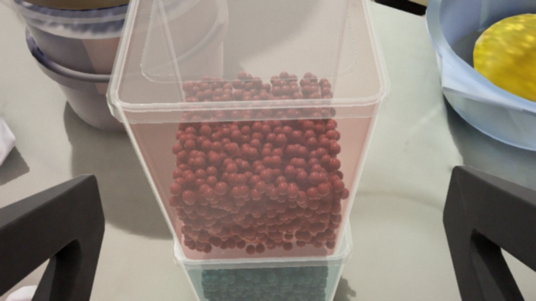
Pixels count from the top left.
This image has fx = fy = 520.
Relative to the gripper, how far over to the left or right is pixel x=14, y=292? left: 9.5 cm
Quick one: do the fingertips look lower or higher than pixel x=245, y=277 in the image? higher
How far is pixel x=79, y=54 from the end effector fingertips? 14.5 cm
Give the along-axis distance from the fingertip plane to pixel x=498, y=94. 10.6 cm
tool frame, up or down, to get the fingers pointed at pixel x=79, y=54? down
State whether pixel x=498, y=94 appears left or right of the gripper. right
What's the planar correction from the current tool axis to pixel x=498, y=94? right: 9.4 cm; down: 2.5 cm
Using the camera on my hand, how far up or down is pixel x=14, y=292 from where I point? down: 7.9 cm
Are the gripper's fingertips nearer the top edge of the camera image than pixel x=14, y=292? yes
